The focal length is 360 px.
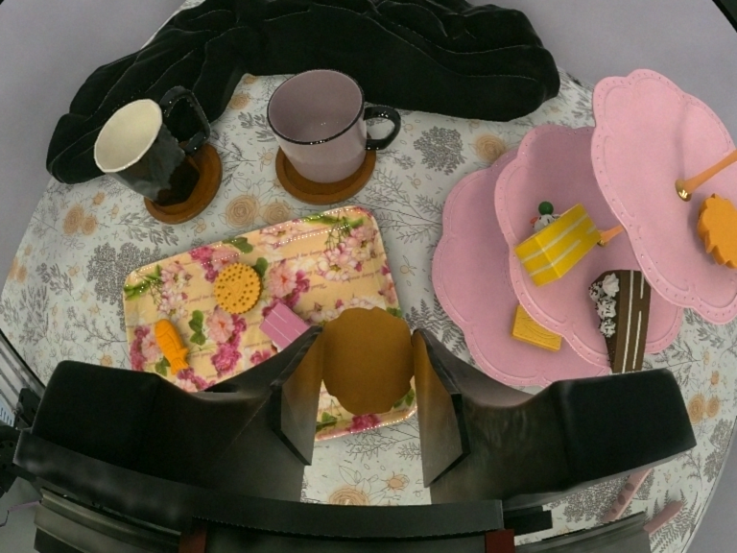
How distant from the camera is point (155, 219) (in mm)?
379

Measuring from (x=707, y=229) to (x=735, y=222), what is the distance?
0.100 ft

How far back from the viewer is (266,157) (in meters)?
0.387

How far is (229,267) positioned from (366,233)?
14.3cm

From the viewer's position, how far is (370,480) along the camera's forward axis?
31.3 cm

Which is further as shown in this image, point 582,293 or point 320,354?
point 582,293

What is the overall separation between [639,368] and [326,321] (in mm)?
276

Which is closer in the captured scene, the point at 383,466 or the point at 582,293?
the point at 582,293

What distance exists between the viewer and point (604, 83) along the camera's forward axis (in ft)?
0.488

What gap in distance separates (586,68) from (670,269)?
433 millimetres

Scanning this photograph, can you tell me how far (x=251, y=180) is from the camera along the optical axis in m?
0.382

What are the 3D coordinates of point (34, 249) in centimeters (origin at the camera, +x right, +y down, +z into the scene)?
(-51.2, -4.2, 38.2)

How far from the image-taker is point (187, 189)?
0.364m

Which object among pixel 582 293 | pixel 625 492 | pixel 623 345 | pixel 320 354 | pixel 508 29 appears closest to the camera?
pixel 320 354

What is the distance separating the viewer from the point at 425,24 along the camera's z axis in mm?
352

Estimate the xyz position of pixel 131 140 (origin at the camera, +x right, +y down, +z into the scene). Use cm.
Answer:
(-26.1, -15.0, 31.9)

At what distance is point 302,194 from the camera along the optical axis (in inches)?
14.40
